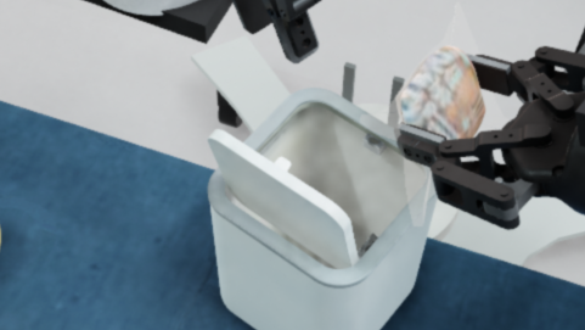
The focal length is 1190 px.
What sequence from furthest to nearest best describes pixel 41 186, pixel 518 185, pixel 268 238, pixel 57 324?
pixel 41 186 → pixel 57 324 → pixel 268 238 → pixel 518 185

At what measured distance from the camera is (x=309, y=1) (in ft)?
2.29

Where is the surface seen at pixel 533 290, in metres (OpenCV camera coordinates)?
(0.201, 0.105, 1.000)

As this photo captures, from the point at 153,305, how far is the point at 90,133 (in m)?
0.19

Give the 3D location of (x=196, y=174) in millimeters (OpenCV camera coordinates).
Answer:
(-86, 9, 1062)

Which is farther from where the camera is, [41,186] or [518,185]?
[41,186]

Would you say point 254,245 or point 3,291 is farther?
point 3,291

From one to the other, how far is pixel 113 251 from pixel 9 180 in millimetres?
123

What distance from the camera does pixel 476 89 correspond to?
0.79 m

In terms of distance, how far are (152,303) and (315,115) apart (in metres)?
0.21

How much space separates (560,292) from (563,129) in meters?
0.31

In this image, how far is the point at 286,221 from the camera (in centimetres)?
83.7

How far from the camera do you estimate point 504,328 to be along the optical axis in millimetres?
980

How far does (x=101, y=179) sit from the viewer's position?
3.471 feet

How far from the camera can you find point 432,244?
1024mm

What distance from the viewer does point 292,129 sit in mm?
942

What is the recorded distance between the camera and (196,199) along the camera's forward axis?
3.437ft
